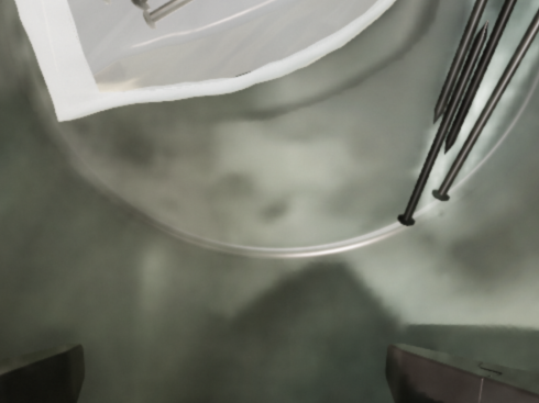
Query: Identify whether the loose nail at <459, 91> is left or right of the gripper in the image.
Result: Right.
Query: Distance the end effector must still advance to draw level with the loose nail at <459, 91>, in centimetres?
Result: 4.1 centimetres forward.
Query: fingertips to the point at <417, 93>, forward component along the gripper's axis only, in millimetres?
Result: 46 millimetres more.
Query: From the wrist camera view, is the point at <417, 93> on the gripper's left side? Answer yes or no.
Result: No
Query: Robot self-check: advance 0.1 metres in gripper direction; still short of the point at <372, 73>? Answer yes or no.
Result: No
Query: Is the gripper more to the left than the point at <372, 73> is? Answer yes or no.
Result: Yes
